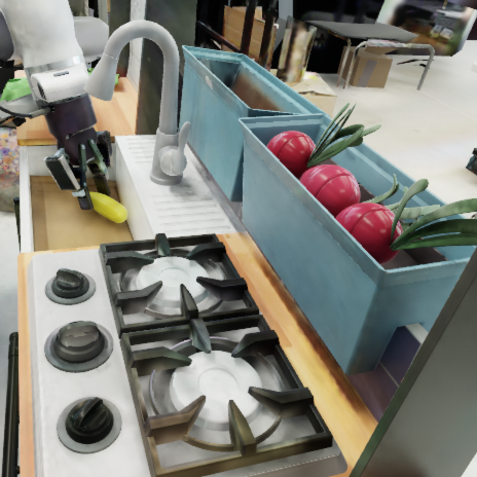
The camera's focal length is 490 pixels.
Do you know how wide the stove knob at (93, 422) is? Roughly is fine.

Roughly 0.03 m.

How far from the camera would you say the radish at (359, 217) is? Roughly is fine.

I'd estimate 0.37 m.

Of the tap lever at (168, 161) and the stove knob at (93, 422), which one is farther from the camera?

That's the tap lever.

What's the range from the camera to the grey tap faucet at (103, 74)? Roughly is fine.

The depth is 0.62 m.

